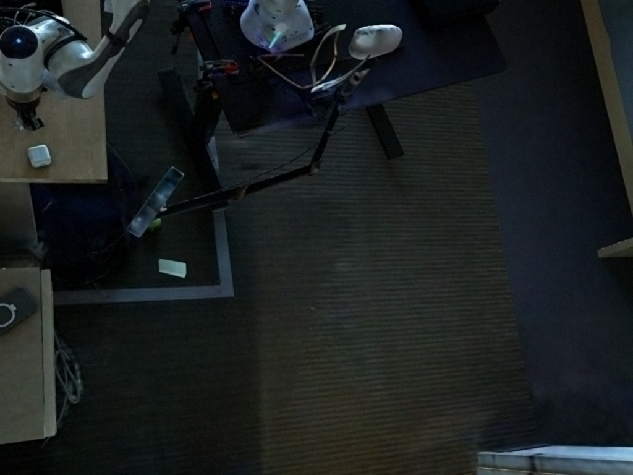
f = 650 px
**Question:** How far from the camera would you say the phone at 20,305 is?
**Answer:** The image puts the phone at 20,305 at a depth of 1.55 meters.

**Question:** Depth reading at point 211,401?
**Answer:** Point 211,401 sits 2.34 meters from the camera.

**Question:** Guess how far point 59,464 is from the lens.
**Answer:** Seen from the camera, point 59,464 lies at a depth of 2.12 meters.

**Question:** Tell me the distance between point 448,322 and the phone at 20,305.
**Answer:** The estimated distance from the phone at 20,305 to point 448,322 is 1.76 meters.

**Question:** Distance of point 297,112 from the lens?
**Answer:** Point 297,112 is at a depth of 1.91 meters.

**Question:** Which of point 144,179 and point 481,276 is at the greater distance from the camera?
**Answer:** Comparing how far point 144,179 and point 481,276 are from the camera, the farther is point 481,276.

